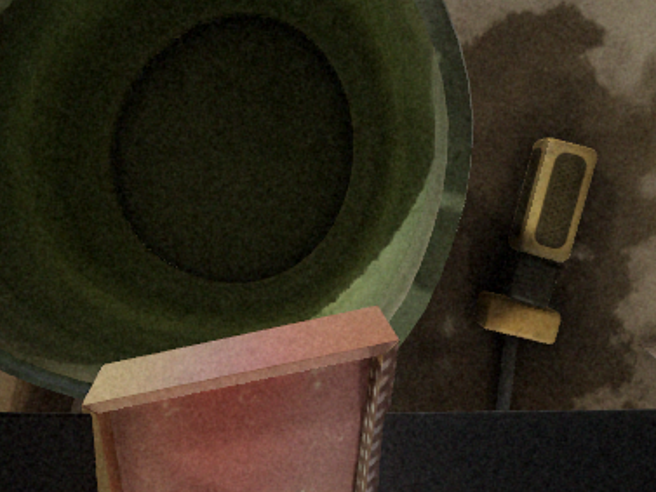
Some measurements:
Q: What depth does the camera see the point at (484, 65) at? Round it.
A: Maybe 12 in.
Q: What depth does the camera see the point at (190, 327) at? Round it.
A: Maybe 8 in.
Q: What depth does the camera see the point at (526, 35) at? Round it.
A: Maybe 12 in.
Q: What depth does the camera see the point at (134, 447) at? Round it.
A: Maybe 3 in.
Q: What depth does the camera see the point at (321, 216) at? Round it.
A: Maybe 11 in.
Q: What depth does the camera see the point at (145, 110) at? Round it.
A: Maybe 11 in.
